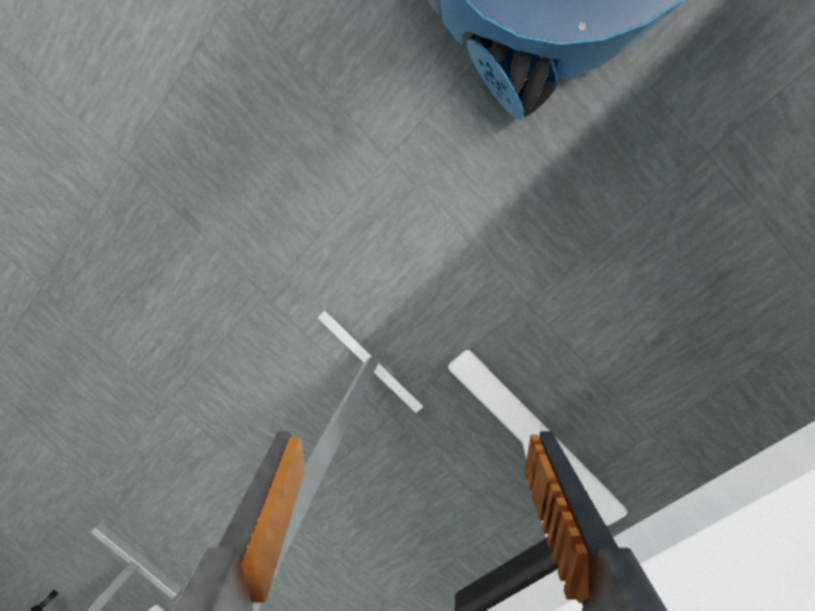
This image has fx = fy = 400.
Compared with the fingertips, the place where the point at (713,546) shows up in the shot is lower.
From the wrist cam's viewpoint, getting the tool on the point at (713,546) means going down.
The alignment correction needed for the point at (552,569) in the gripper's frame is 100mm right and 194mm down.
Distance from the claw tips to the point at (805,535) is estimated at 253mm.
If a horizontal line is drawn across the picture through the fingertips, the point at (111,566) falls below it.
